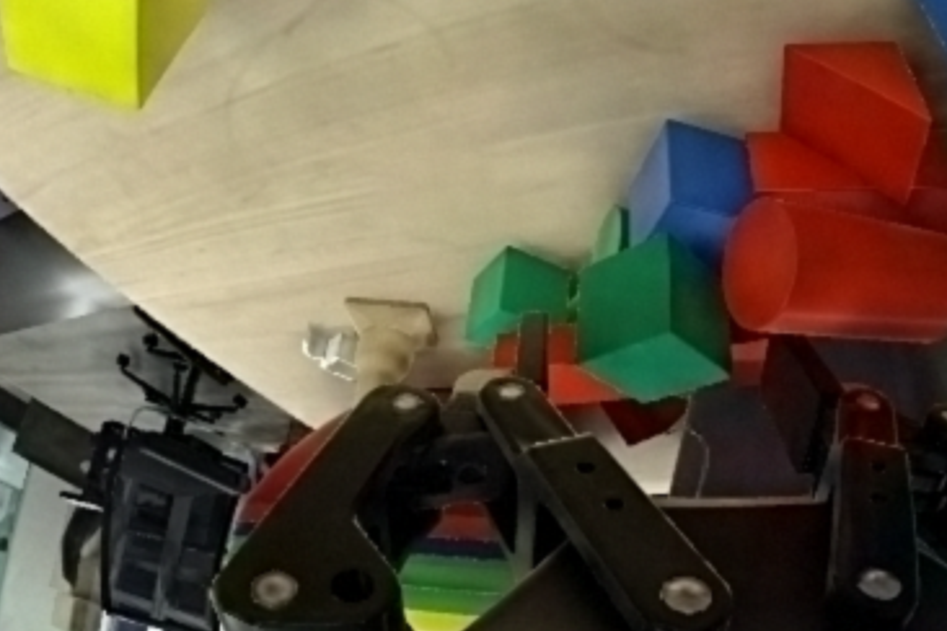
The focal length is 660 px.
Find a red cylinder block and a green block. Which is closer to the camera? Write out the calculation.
Red cylinder block: pixel (790, 285), depth: about 13.1 cm
Green block: pixel (622, 342), depth: about 15.4 cm
Compare the depths: 13.1 < 15.4
Answer: red cylinder block
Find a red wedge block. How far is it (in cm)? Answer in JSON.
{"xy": [881, 128], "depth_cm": 13.9}
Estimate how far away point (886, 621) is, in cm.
6.5
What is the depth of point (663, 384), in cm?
16.7
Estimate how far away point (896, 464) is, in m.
0.09
